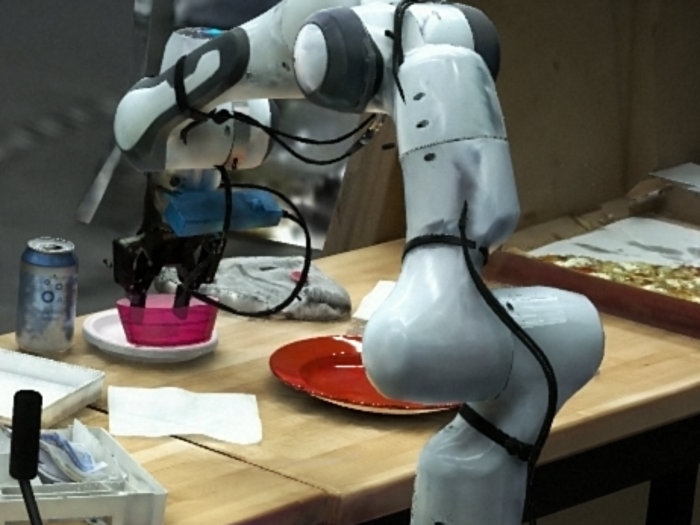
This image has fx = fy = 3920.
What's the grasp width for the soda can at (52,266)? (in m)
Probably around 0.06 metres.
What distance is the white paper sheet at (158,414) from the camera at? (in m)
Approximately 4.28 metres.
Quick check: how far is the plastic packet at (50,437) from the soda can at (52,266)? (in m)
The distance is about 0.49 metres.
